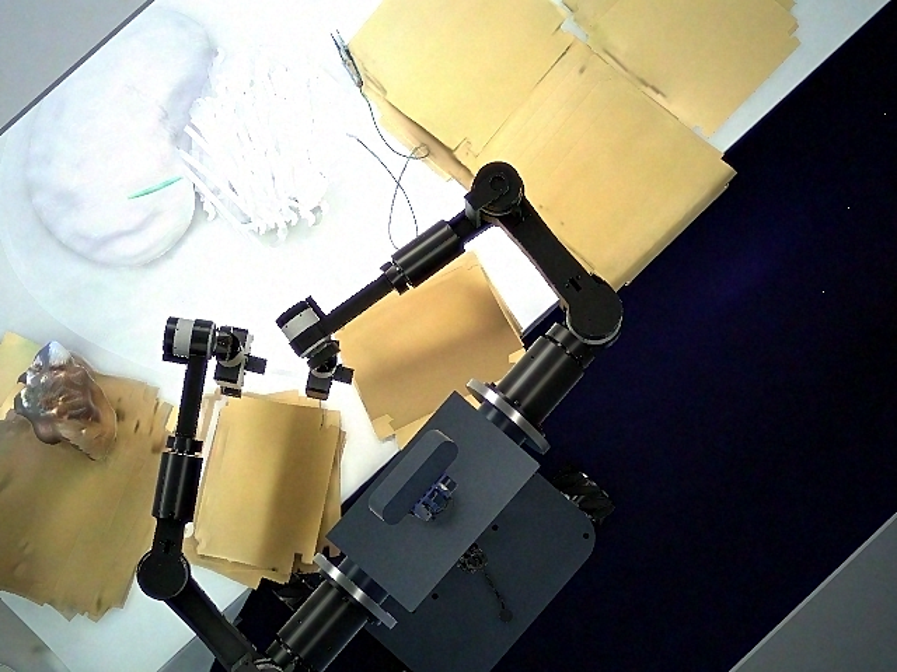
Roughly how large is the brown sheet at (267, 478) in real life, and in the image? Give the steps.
True size ~ 29.8 cm
Endpoints: (250, 563), (283, 403)
Size in pixels = sqrt((283 - 250)**2 + (563 - 403)**2) = 163 px
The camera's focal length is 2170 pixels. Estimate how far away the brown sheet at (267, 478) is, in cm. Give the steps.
Distance = focal length * true size / size in pixels = 2170 * 29.8 / 163 = 396.7 cm
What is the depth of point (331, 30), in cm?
407.2
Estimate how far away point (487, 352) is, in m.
3.995
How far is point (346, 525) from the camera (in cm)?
335.9
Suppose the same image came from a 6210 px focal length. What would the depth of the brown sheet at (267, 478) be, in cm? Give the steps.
Distance = focal length * true size / size in pixels = 6210 * 29.8 / 163 = 1135.3 cm
